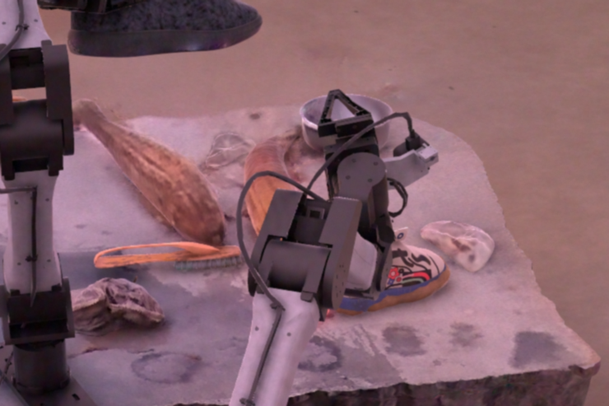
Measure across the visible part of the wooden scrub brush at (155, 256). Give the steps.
Actual size ≈ 19.2 cm
Edge pixels: (95, 256), (239, 256)
Size in pixels = 239 − 95 = 144 px
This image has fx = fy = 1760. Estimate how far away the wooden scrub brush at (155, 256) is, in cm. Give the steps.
Distance = focal length × actual size ÷ size in pixels = 1760 × 19.2 ÷ 144 = 234.7 cm
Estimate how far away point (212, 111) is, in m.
3.60
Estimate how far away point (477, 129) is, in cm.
349.5
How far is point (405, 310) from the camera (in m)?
2.25
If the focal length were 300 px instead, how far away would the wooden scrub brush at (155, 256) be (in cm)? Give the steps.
Distance = focal length × actual size ÷ size in pixels = 300 × 19.2 ÷ 144 = 40.0 cm
